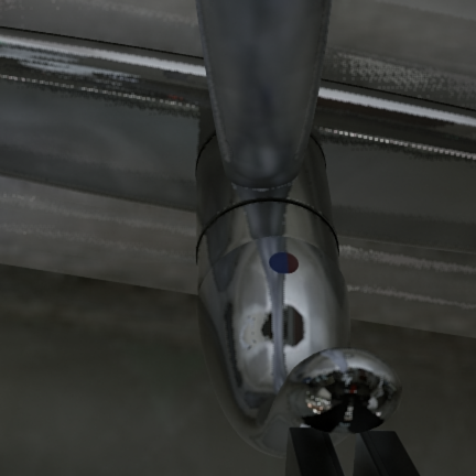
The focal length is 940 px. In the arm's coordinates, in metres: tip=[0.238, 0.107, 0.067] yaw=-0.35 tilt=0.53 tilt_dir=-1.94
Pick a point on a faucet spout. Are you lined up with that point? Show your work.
Faucet spout: at (261, 68)
Going straight down, the gripper lands at: (330, 432)
Gap right in the picture ≈ -0.014 m
Gap up in the picture ≈ 0.039 m
Picture right, in the arm's axes = (cos(yaw), sin(yaw)) = (cos(-0.35), sin(-0.35)) = (0.939, -0.343)
Picture up, in the arm's axes = (-sin(yaw), cos(yaw)) = (0.343, 0.939)
Move = gap right · picture right + gap up · picture up = -0.014 · (0.939, -0.343) + 0.039 · (0.343, 0.939) = (0.000, 0.041) m
Target = tip + move = (0.238, 0.107) + (0.000, 0.041) = (0.238, 0.148) m
Distance to move = √(0.000² + 0.041²) = 0.041 m
Lined up (within 0.02 m)? 0.041 ≥ 0.02, so no
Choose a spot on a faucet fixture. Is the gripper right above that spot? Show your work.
Faucet fixture: at (266, 332)
Going straight down, the gripper lands at: (330, 432)
Gap right in the picture ≈ -0.007 m
Gap up in the picture ≈ -0.033 m, after correcting for the viewing angle (in raw pixels, the point is above the landing spot)
Picture right, in the arm's axes = (cos(yaw), sin(yaw)) = (cos(-0.35), sin(-0.35)) = (0.939, -0.343)
Picture up, in the arm's axes = (-sin(yaw), cos(yaw)) = (0.343, 0.939)
Move = gap right · picture right + gap up · picture up = -0.007 · (0.939, -0.343) + (-0.033) · (0.343, 0.939) = (-0.018, -0.029) m
Target = tip + move = (0.238, 0.107) + (-0.018, -0.029) = (0.220, 0.078) m
Distance to move = √((-0.018)² + (-0.029)²) = 0.034 m
Lined up (within 0.02 m)? 0.034 ≥ 0.02, so no
